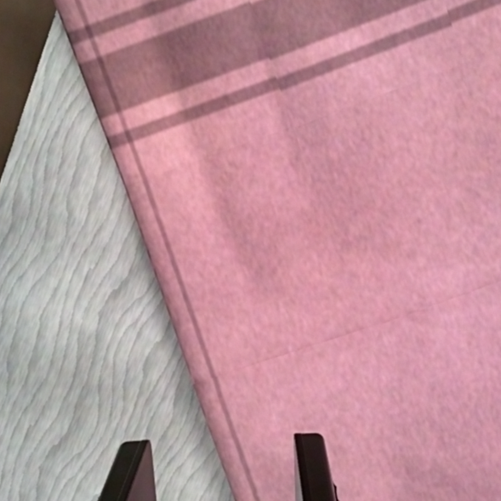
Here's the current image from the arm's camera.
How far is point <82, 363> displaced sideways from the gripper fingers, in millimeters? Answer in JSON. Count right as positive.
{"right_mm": -57}

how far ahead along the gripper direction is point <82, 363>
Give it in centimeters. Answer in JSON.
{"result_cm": 8.1}

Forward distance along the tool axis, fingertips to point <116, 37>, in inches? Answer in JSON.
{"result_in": 3.0}

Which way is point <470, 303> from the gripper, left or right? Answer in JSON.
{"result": "right"}

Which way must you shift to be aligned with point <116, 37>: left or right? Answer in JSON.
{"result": "left"}

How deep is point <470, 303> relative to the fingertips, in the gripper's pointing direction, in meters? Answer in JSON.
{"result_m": 0.065}

